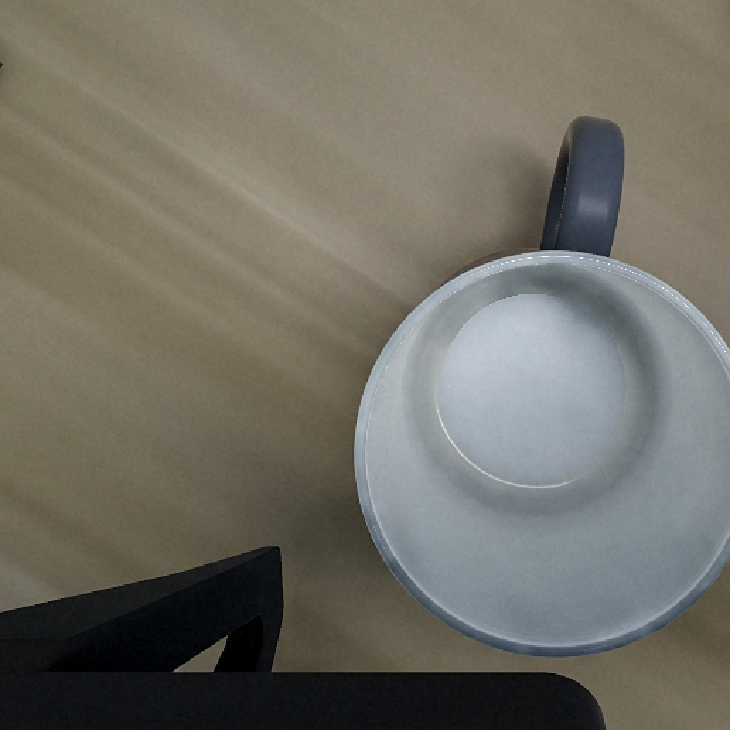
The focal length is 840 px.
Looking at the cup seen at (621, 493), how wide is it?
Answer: 7.7 centimeters
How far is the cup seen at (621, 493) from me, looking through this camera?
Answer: 23.7 centimeters
